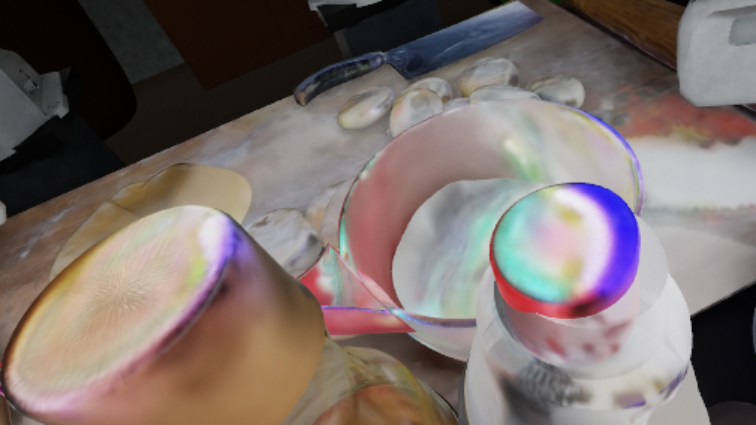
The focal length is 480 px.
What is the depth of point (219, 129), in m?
0.547
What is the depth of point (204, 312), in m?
0.071
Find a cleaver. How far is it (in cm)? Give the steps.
Location: (508, 23)
Edge pixels: (295, 98), (538, 14)
Span in the image = √((538 − 295)² + (98 − 14)²) = 257 px
Physical span ≈ 29.3 cm
Distance = focal length × physical span / span in the image = 480 × 29.3 / 257 = 54.7 cm
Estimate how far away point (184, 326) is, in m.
0.070
